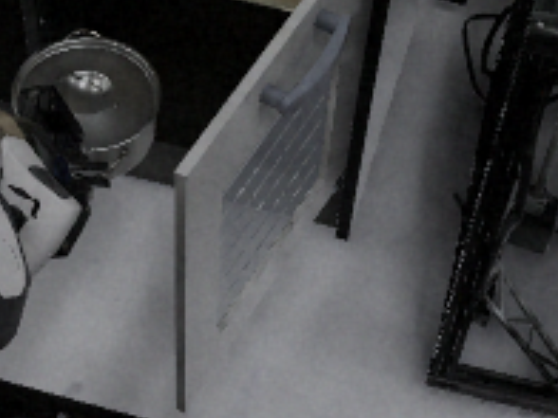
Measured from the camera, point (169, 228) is 1.43 m away.
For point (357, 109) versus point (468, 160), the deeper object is point (468, 160).
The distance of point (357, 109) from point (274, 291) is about 0.22 m.
